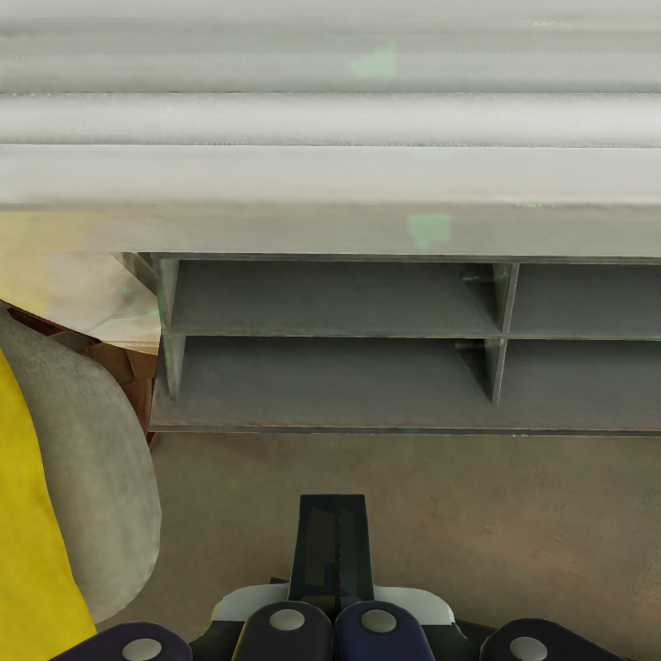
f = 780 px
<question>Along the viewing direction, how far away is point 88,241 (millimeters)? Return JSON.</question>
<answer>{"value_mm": 139}</answer>
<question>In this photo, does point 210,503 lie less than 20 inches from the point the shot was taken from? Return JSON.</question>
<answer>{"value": false}</answer>
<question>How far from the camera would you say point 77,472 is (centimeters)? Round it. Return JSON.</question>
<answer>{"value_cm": 45}</answer>
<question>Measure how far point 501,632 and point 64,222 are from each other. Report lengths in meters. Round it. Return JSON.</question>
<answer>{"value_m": 0.09}</answer>
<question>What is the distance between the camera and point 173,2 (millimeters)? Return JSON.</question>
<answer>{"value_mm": 104}</answer>
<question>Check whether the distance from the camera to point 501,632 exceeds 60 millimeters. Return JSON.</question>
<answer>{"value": true}</answer>
